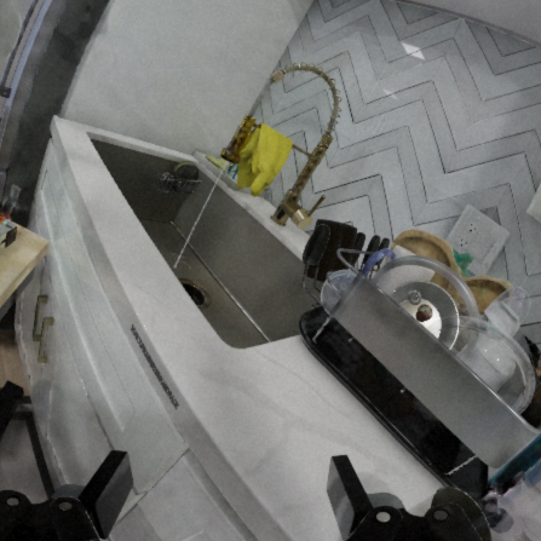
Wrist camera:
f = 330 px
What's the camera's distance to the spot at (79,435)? It's 19.6 inches away.
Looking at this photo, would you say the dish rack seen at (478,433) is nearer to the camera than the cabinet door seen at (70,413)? yes
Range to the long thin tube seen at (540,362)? The camera is 12.3 inches from the long thin tube seen at (540,362).
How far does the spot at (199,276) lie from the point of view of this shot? Depth: 36.1 inches.
